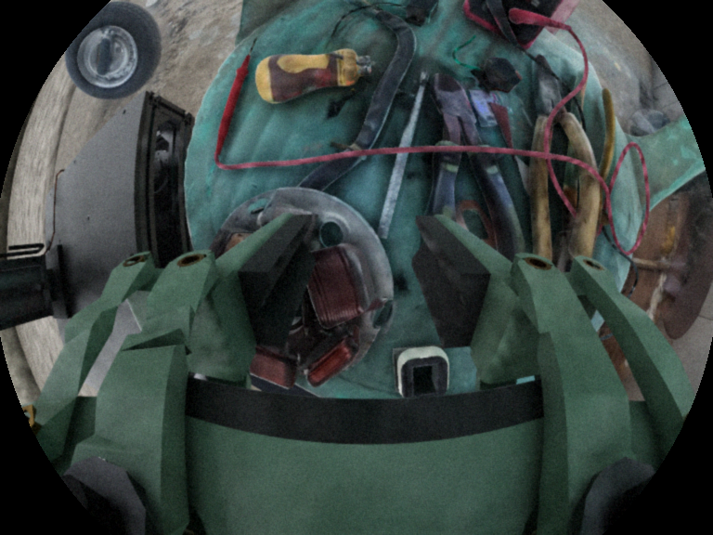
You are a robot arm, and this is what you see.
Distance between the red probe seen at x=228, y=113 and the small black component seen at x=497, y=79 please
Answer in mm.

187 mm

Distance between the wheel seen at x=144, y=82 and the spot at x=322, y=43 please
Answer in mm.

1027 mm

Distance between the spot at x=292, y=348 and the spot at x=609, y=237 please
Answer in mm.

245 mm

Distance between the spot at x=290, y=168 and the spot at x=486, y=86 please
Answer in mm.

148 mm

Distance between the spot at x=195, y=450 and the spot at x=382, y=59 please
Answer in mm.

202 mm

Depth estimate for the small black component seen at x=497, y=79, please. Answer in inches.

4.5 in

